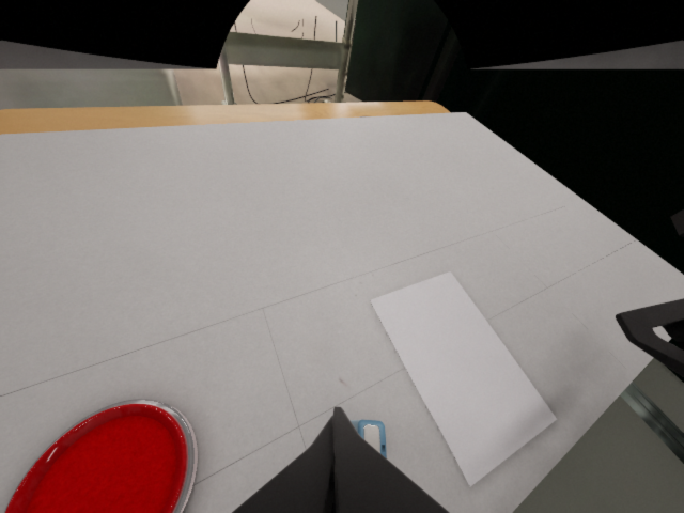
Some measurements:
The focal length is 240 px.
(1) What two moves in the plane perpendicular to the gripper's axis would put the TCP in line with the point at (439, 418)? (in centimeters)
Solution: Right 7.5 cm, down 5.5 cm.
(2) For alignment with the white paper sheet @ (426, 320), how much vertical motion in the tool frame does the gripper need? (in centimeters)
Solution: Up 0.6 cm.
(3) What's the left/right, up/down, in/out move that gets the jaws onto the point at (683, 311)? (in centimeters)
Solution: Right 19.3 cm, up 3.8 cm, forward 3.7 cm.
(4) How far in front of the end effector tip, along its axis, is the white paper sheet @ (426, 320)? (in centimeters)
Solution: 12.9 cm.
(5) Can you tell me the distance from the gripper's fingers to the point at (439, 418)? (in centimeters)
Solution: 12.3 cm.
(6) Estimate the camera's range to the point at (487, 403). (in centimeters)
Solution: 19.5 cm.
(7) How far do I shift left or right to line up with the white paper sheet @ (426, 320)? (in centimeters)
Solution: Right 8.2 cm.
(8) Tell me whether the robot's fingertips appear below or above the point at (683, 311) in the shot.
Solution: Below.
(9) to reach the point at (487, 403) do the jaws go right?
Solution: Yes.
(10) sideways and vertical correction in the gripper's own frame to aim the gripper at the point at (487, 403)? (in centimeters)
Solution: Right 11.9 cm, down 5.1 cm.
